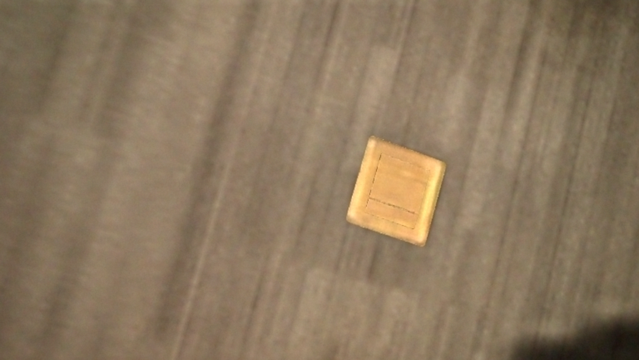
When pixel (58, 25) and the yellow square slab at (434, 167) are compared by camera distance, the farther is the yellow square slab at (434, 167).
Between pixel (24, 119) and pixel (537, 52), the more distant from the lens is pixel (537, 52).
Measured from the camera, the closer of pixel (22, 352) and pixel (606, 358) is pixel (22, 352).
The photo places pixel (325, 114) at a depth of 39.5 inches.
